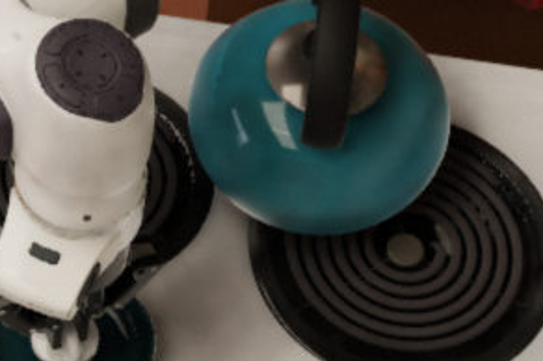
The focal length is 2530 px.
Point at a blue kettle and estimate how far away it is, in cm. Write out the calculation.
Position in the image: (343, 153)
Edge pixels: (187, 117), (450, 117)
Size in pixels = 450 − 187 = 263 px
Actual size ≈ 20.4 cm
Distance from the camera = focal length × actual size / size in pixels = 2530 × 20.4 / 263 = 196.2 cm
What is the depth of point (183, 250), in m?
1.971
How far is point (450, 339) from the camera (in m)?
1.956
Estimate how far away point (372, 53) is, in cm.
193.9
